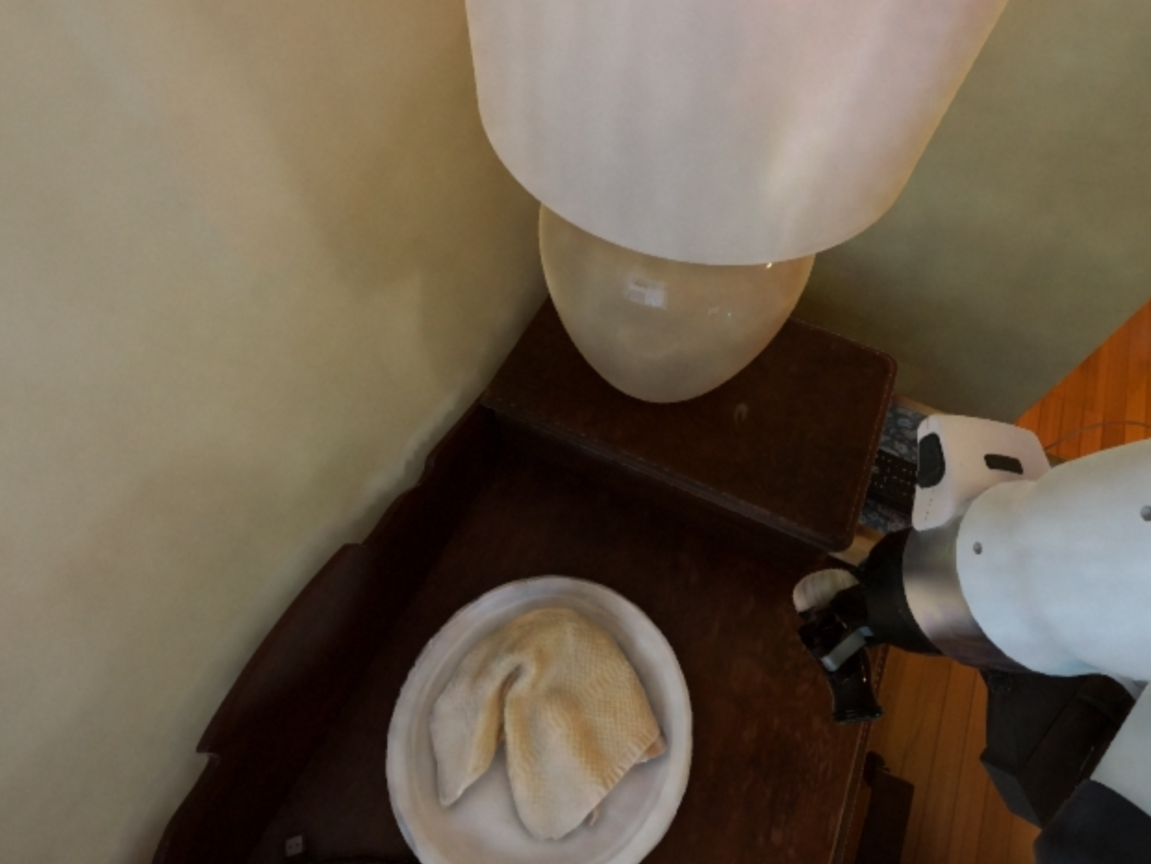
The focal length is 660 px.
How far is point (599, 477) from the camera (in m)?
0.715
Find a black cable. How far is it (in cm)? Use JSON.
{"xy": [297, 861], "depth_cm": 53.6}
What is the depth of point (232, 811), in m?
0.501
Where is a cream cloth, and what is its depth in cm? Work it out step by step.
Position in the image: (579, 744)
Edge pixels: (464, 658), (603, 797)
Span in pixels = √((603 - 464)² + (797 - 658)²) = 197 px
Real span ≈ 16.9 cm
Distance = focal length × real span / span in pixels = 660 × 16.9 / 197 = 56.6 cm
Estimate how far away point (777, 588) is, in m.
0.691
